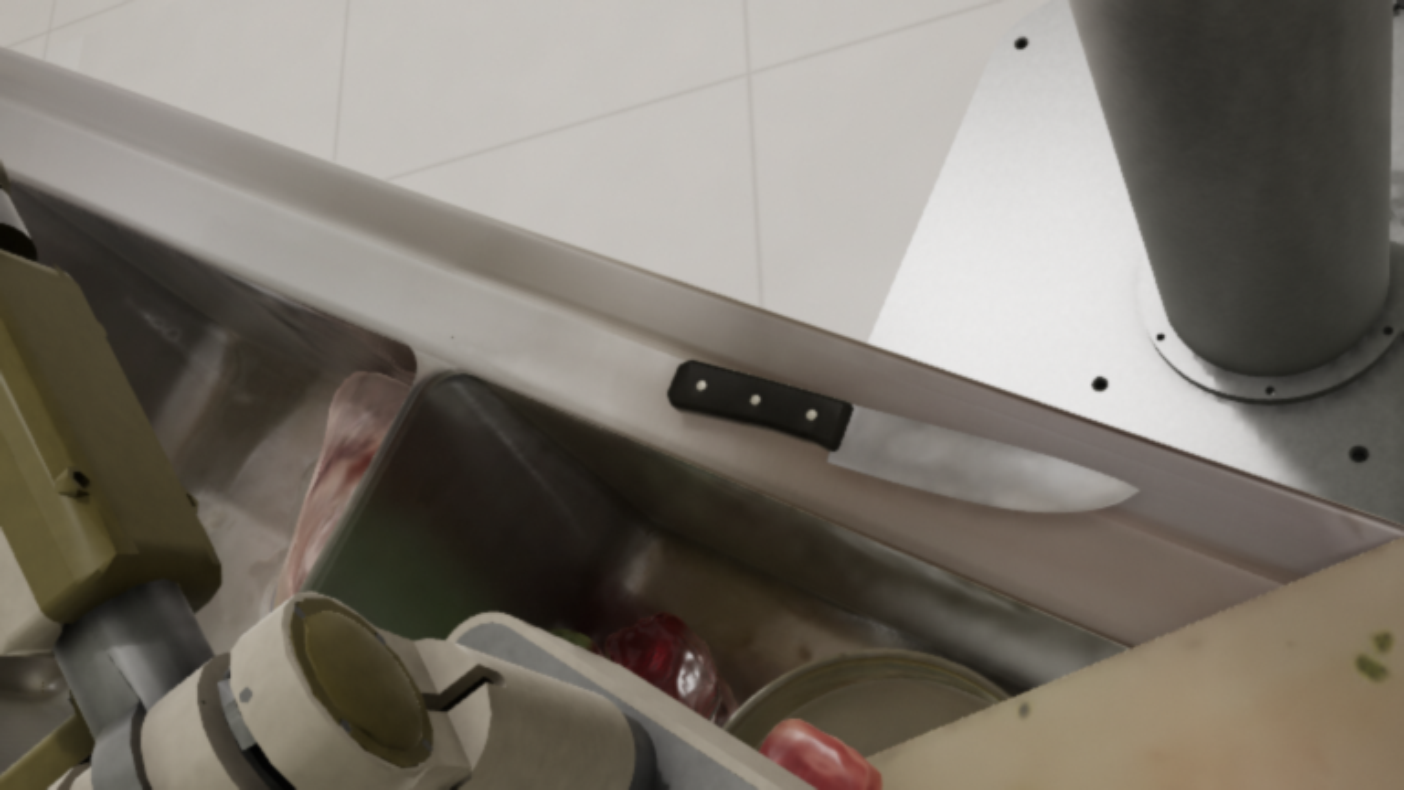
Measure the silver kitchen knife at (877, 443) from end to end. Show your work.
Physical span ~ 22.7 cm
Edges: (669, 386), (1108, 506)
Span in the image = sqrt((1108 - 669)**2 + (506 - 386)**2) = 455 px
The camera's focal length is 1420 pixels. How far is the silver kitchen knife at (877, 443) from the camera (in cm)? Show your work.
Distance from the camera = focal length * physical span / span in the image = 1420 * 22.7 / 455 = 70.8 cm
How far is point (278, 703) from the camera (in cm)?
30.1
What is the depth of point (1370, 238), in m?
0.89
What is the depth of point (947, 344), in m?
1.15
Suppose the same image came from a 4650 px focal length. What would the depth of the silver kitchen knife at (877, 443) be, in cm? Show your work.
Distance from the camera = focal length * physical span / span in the image = 4650 * 22.7 / 455 = 232.0 cm
